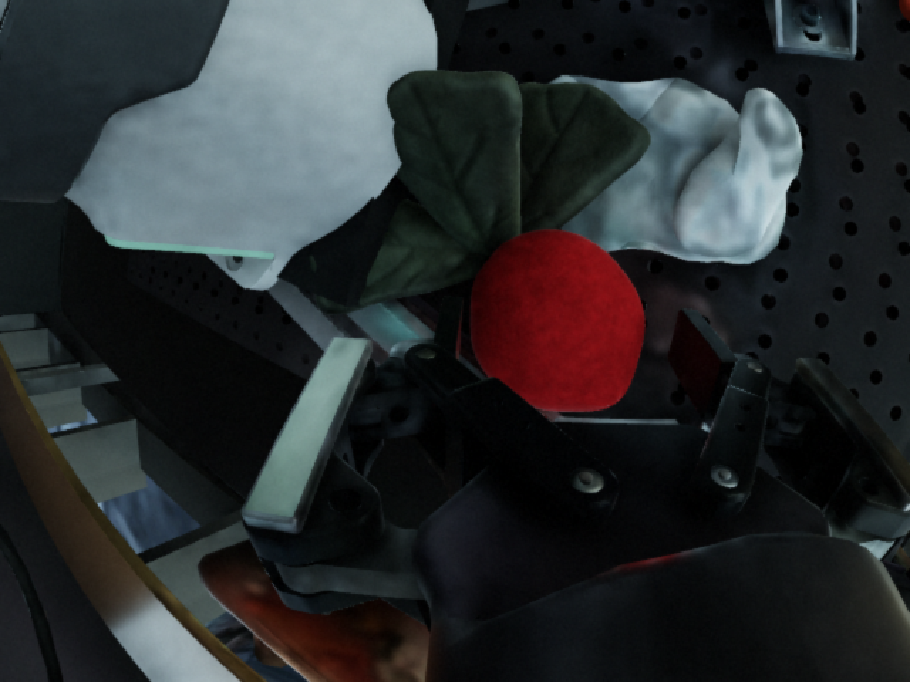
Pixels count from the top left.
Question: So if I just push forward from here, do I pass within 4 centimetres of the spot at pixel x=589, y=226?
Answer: Yes

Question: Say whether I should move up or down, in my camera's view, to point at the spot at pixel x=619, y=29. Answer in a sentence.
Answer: Shift up.

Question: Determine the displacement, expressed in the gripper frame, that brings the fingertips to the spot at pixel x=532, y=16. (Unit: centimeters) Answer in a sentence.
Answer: The fingertips need to go 1.0 centimetres to the left, 12.4 centimetres up and 9.1 centimetres forward.

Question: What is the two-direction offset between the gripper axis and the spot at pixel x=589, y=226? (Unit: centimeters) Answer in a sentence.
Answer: To center the spot at pixel x=589, y=226 on the tool axis, the gripper moves 1.2 centimetres to the right and 2.6 centimetres up.

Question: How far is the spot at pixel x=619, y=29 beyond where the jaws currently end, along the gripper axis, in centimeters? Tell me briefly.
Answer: 7.0 centimetres.

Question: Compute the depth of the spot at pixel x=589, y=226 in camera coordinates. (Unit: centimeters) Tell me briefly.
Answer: Roughly 18.4 centimetres from the viewpoint.

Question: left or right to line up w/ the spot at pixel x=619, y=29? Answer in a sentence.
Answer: I'd say right.

